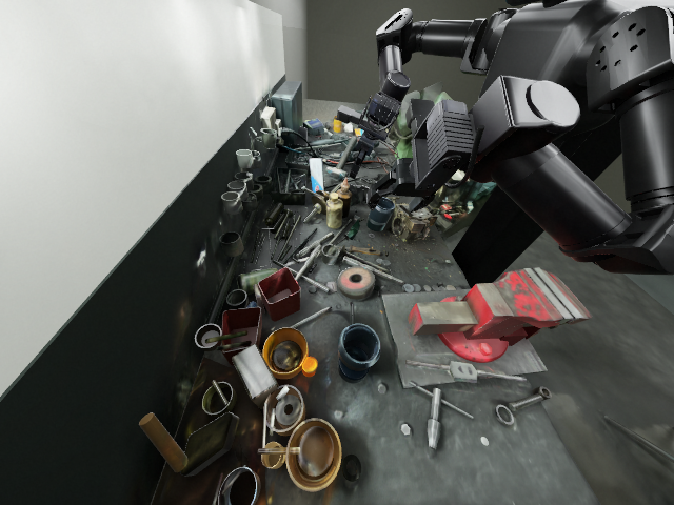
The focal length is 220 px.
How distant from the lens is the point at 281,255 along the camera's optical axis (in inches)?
25.83

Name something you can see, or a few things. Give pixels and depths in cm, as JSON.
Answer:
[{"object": "grey tin", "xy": [261, 386], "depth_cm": 34.4}, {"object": "olive green cup", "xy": [206, 405], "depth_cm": 34.9}, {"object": "cream plastic bottle", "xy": [333, 213], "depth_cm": 70.3}]

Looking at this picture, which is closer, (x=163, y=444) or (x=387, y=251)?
(x=163, y=444)

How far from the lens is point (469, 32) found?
0.65 meters

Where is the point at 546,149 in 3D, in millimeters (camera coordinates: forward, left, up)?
(293, -281, 138)

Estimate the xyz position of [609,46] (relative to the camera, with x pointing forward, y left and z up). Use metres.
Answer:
(0.336, -0.420, 0.318)

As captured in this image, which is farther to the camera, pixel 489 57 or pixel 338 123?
pixel 338 123

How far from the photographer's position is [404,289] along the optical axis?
58.7 centimetres

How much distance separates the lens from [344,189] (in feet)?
2.38

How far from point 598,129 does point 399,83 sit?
0.53m

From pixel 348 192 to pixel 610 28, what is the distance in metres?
0.57

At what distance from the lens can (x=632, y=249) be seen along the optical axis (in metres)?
0.26

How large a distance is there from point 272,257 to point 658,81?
767 millimetres

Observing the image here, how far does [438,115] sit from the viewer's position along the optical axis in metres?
0.31

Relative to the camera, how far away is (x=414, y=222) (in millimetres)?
681

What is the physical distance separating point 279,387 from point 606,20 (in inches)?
32.90

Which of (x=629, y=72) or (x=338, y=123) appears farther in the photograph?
(x=338, y=123)

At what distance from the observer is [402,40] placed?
0.74 m
